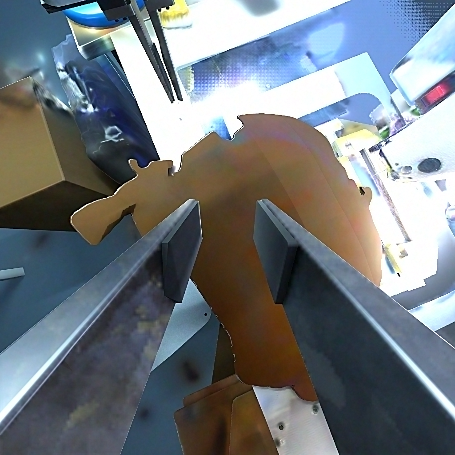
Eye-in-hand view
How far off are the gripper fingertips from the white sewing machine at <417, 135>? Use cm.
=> 27.1 cm
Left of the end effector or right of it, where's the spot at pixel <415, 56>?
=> right
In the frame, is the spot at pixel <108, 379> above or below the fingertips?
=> below
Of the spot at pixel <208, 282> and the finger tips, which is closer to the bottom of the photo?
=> the spot at pixel <208, 282>
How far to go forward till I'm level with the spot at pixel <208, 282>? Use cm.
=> 10.9 cm
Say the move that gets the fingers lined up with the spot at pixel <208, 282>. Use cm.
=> left: 3.8 cm, then down: 17.6 cm
